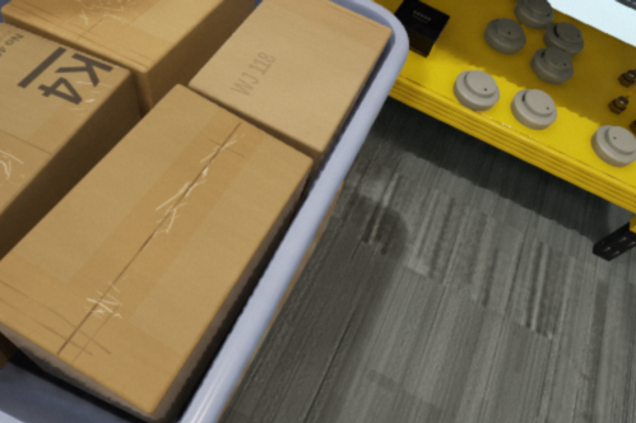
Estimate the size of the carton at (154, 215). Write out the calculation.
Physical span ~ 26.6 cm
Edge pixels: (58, 377), (220, 107)
Span in the image = sqrt((220 - 58)**2 + (377 - 107)**2) = 315 px
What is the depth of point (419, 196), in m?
1.143
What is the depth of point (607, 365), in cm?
102.9
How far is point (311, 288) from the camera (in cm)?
97.3
